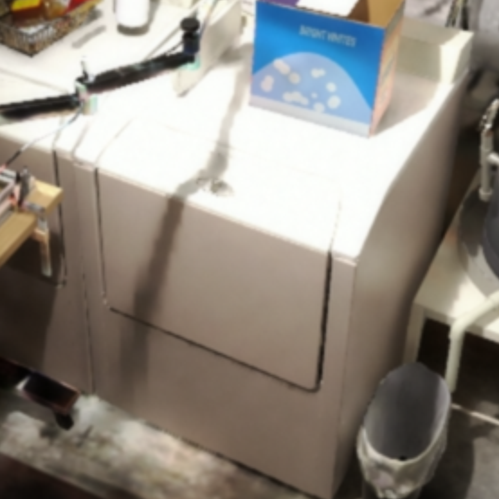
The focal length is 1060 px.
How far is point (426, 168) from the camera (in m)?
2.42
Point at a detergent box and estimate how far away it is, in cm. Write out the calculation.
Position in the image: (323, 67)
Opposite edges: (255, 2), (399, 32)
Span in pixels = √((399 − 255)² + (32 − 2)²) = 147 px
Actual span ≈ 30.6 cm
Depth = focal length × actual span / span in pixels = 1060 × 30.6 / 147 = 220.7 cm
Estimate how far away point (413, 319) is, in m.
2.60
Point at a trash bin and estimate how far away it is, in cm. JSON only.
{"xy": [408, 442], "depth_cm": 268.9}
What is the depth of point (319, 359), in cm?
230.2
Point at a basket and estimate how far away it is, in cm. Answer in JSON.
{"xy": [29, 51], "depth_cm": 247.6}
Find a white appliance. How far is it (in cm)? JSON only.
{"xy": [262, 227], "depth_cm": 215.8}
